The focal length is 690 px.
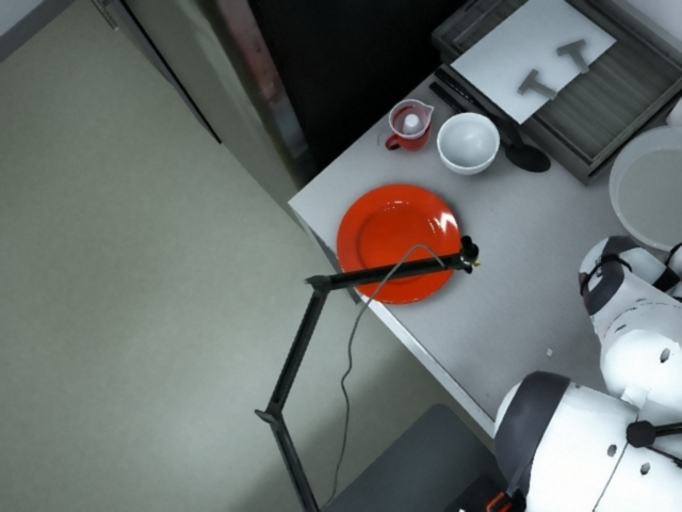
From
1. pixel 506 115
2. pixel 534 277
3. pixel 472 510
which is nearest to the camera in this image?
pixel 472 510

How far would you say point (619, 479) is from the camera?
58.3cm

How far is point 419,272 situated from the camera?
43.39 inches

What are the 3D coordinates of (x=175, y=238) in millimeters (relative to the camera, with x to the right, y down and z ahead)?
(-619, -66, 2581)

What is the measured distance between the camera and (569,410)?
61.5 cm

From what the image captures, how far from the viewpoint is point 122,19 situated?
92.70 inches

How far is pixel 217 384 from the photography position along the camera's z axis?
2.406 metres

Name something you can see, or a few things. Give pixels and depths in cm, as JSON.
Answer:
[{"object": "grey tray", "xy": [582, 168], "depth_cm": 140.3}, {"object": "clear measuring cup", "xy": [423, 111], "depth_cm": 147.8}, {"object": "white board", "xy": [508, 61], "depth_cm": 147.6}, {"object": "white bowl", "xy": [478, 146], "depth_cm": 150.7}, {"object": "red mug", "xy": [413, 146], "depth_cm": 149.4}, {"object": "black cooking utensil", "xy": [506, 128], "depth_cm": 149.7}]

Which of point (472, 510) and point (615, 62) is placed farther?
point (615, 62)

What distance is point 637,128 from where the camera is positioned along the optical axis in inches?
56.15

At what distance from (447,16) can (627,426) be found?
118.6 cm

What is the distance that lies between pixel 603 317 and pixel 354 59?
83.9 centimetres

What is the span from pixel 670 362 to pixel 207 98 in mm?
1443

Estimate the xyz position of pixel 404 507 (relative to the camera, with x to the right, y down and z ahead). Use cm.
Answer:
(11.1, 43.8, 120.5)

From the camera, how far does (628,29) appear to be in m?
1.451

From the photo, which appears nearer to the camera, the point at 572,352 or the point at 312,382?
the point at 572,352

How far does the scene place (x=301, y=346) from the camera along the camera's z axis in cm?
113.1

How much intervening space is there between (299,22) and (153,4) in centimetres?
34.0
